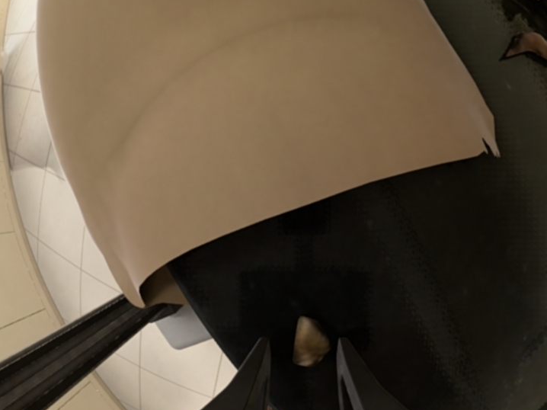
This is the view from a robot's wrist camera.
**Question:** How far to the left or right of where the gripper is pointing is the surface at column 455, row 231?
**Answer:** 2.6 inches to the right.

**Question:** How far to the left or right of where the gripper is pointing is the surface at column 538, row 99?
**Answer:** 5.1 inches to the right.

**Question:** fingertips to the surface at column 538, row 99, forward component along the gripper's pointing direction only?
**Answer:** About 1.7 inches.

**Question:** For the surface at column 455, row 231, give the up-or-down offset from the gripper's boresight in the wrist image.
**Answer:** 1.6 inches up.

**Question:** where's the surface at column 295, row 228 from the tool tip, lateral vertical and depth
**Answer:** 0.1 inches to the left, 1.8 inches up, 0.9 inches forward.

**Question:** From the fingertips, how far forward (along the gripper axis) is the surface at column 455, row 231?
**Answer:** About 0.8 inches.

